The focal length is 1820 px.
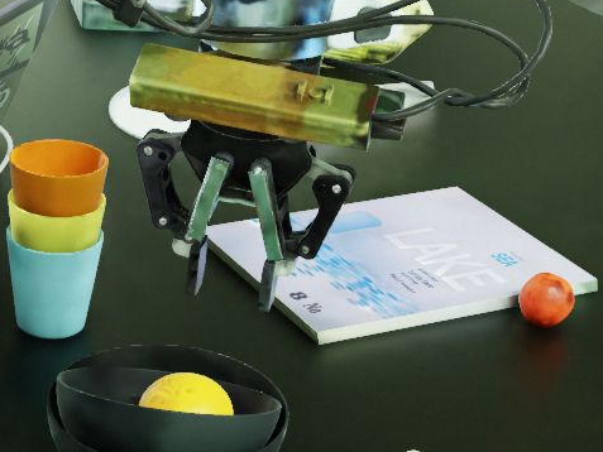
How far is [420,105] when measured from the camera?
3.333 feet

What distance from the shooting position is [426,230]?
1.69m

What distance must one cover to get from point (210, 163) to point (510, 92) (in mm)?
1020

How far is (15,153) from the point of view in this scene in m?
1.43

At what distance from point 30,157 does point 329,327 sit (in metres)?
0.28

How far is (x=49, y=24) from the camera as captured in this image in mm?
2143

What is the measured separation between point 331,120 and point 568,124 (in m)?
1.04

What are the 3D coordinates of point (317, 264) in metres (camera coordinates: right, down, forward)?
(0.014, 0.034, 1.605)

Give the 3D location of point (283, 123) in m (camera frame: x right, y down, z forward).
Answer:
(-0.010, -0.058, 1.021)

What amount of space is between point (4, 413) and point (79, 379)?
0.09 metres

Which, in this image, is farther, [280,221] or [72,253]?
[72,253]

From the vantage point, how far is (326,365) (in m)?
1.47

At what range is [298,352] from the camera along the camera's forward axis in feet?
4.87

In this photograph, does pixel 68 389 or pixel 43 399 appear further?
pixel 43 399

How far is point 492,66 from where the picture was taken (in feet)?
7.11

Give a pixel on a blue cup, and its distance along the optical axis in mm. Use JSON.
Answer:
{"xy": [49, 302], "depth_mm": 1438}

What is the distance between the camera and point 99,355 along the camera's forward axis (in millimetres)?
1327

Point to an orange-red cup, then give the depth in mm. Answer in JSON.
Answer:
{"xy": [80, 177], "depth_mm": 1392}

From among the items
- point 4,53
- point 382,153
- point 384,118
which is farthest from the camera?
point 382,153

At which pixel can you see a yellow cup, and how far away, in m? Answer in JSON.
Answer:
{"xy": [53, 232], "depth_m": 1.407}
